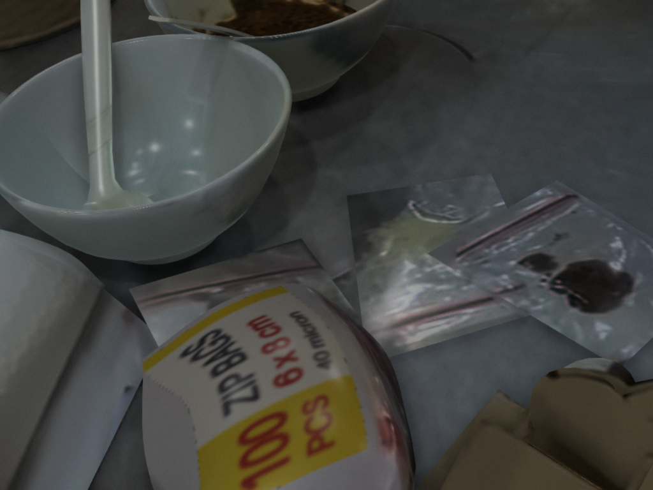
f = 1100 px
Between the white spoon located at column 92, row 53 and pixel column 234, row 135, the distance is 0.057 m.
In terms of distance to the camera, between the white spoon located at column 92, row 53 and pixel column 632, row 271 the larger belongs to the white spoon located at column 92, row 53.
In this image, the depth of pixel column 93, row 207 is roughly 0.378 m.
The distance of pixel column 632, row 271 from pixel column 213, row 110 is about 0.156 m.
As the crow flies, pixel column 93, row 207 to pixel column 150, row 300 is 0.058 m.
